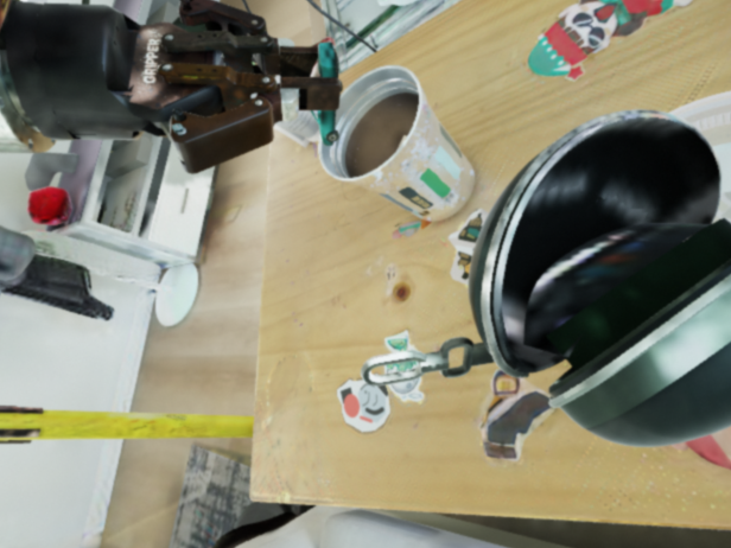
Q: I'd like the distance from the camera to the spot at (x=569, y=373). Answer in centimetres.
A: 14.3 cm
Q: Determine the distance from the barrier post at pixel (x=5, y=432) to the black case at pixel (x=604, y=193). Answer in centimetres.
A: 116.6 cm
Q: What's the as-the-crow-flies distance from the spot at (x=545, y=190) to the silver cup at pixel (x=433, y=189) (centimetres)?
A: 20.2 cm
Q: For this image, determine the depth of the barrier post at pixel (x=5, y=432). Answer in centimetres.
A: 93.6 cm
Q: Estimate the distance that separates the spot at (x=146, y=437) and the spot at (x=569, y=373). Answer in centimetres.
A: 125.3 cm
